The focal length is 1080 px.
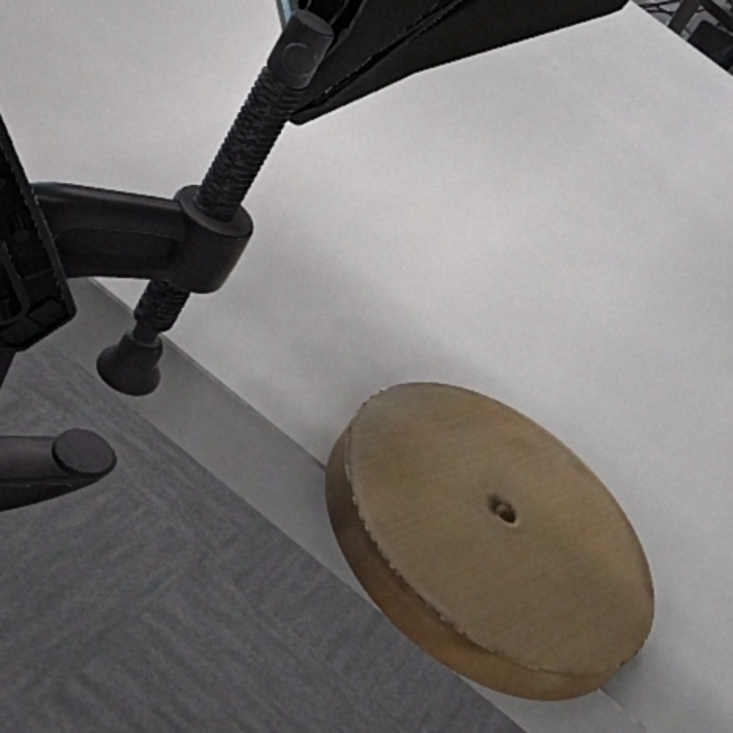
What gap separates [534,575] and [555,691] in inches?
1.08

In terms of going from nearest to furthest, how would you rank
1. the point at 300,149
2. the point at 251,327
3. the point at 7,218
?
1. the point at 7,218
2. the point at 251,327
3. the point at 300,149

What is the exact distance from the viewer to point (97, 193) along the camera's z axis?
0.671 feet

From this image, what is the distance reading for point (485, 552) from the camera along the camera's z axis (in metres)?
0.254

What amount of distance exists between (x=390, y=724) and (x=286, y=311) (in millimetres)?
951

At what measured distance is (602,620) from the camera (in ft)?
0.843

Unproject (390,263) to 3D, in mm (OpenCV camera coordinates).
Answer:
(8, -34, 357)

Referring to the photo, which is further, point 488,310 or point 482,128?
point 482,128

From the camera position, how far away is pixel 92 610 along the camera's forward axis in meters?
1.095

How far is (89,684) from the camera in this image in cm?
103.5

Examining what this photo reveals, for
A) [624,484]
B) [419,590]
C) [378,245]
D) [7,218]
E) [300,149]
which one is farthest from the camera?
[300,149]

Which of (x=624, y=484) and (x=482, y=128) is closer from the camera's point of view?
(x=624, y=484)

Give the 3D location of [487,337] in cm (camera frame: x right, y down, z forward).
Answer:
(4.0, -1.0, 35.3)

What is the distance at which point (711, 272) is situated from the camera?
0.511 meters

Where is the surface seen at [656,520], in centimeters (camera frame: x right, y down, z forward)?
(8.8, 4.7, 32.3)

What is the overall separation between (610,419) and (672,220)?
0.219 meters

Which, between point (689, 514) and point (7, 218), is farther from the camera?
point (689, 514)

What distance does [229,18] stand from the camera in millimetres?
440

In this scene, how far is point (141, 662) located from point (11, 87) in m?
0.850

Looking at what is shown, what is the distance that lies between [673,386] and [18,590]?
2.740 ft

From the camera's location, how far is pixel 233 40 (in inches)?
16.74

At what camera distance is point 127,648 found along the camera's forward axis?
1083 mm

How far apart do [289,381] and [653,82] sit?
546 millimetres
